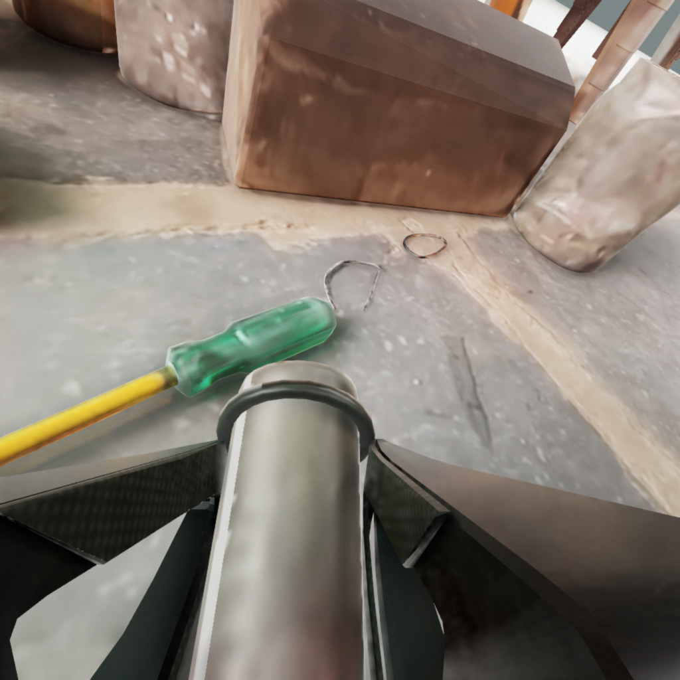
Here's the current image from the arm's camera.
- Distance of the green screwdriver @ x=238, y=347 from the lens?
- Around 186 millimetres.
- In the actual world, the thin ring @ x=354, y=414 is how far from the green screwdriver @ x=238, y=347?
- Roughly 116 millimetres.
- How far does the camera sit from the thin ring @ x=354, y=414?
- Approximately 81 millimetres.
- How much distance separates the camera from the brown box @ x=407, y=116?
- Depth: 294 millimetres.
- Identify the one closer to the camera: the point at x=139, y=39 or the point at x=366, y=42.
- the point at x=366, y=42
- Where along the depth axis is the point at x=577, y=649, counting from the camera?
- It's about 16 millimetres away.
